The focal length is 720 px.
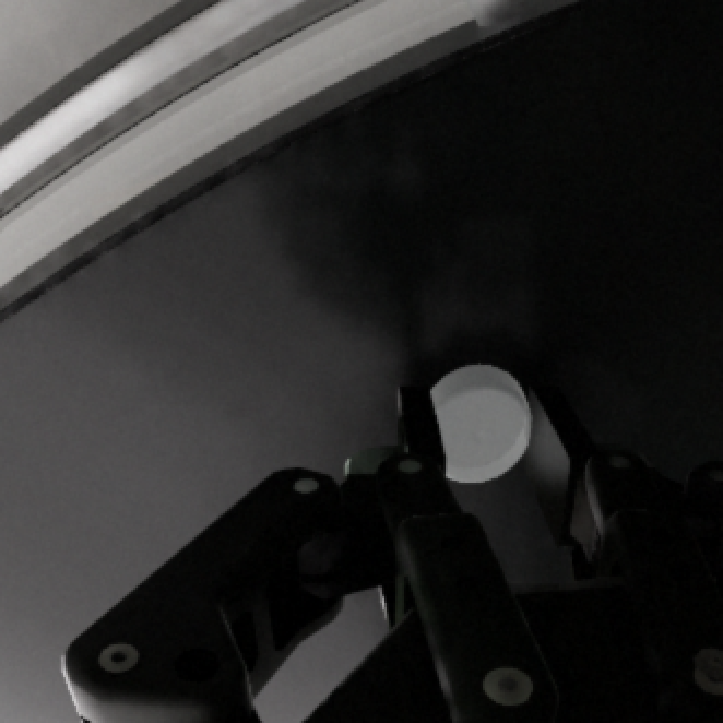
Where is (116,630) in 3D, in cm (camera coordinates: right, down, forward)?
(-3.2, 3.4, 8.5)

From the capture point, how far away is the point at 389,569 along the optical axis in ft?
0.400

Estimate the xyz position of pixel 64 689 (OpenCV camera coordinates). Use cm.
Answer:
(-10.9, 11.7, 22.8)

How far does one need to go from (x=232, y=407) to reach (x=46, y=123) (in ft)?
0.266

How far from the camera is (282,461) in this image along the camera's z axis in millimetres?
184

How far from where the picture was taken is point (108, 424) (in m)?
0.177

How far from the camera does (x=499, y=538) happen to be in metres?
0.200

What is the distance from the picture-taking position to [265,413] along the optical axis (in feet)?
0.583

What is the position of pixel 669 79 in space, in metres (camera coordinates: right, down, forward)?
(0.067, -0.064, 0.142)

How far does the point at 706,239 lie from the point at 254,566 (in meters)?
0.130

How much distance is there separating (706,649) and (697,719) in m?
0.010

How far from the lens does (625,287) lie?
0.165 metres

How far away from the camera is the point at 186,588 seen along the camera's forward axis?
0.093 metres

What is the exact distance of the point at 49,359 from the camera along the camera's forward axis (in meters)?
0.168

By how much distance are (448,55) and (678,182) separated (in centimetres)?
6.0

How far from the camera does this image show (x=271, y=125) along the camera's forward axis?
163 mm
